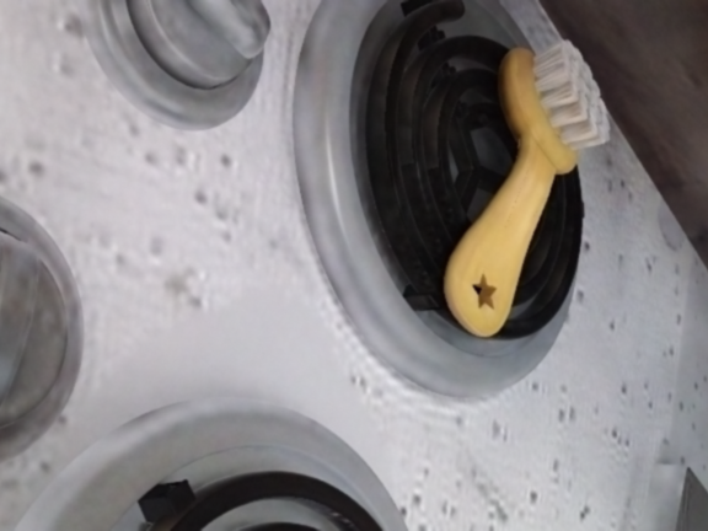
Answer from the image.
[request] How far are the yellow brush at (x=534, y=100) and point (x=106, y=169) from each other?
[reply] 13.2 centimetres
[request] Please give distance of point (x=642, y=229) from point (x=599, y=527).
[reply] 12.5 centimetres
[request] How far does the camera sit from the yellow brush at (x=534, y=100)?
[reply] 30.3 centimetres
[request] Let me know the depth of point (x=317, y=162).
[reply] 27.2 centimetres
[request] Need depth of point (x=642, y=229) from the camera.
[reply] 42.7 centimetres
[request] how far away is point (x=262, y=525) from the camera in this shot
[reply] 22.6 centimetres
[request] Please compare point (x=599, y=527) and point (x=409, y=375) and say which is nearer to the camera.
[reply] point (x=409, y=375)
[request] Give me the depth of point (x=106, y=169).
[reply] 22.9 centimetres
